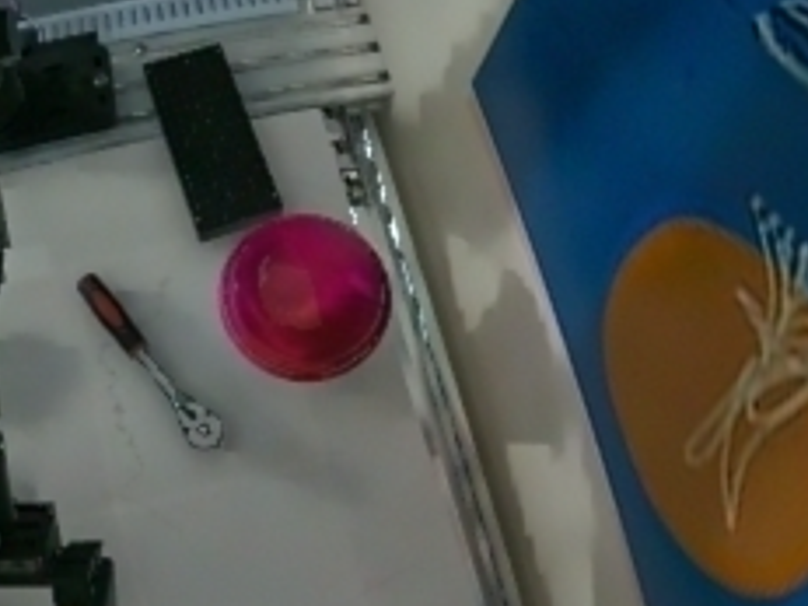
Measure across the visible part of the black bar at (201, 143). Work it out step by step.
Actual size ≈ 6.3 cm
Edge pixels: (168, 155), (251, 127)
Size in the image = √((251 - 168)² + (155 - 127)²) = 88 px
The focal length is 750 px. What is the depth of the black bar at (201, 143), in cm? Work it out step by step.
Distance = focal length · actual size / size in the image = 750 · 6.3 / 88 = 53.7 cm
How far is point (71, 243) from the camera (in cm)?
50.4
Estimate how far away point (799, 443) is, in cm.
23.7
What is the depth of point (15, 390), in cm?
46.4
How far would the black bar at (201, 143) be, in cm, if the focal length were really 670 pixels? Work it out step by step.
Distance = focal length · actual size / size in the image = 670 · 6.3 / 88 = 48.0 cm
